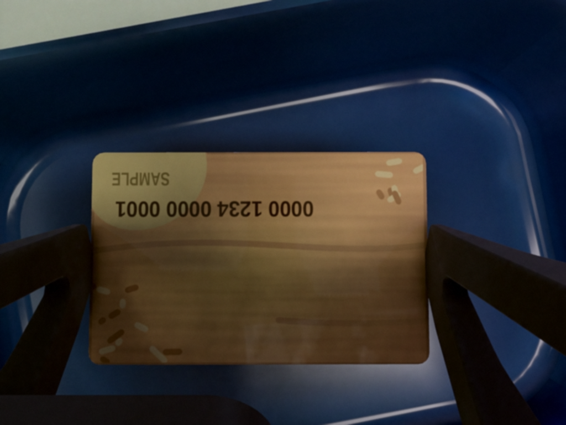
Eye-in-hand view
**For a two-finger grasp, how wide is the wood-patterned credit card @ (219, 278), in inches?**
2.1 in

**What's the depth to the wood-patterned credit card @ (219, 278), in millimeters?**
122 mm

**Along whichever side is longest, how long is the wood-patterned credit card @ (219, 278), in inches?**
3.4 in

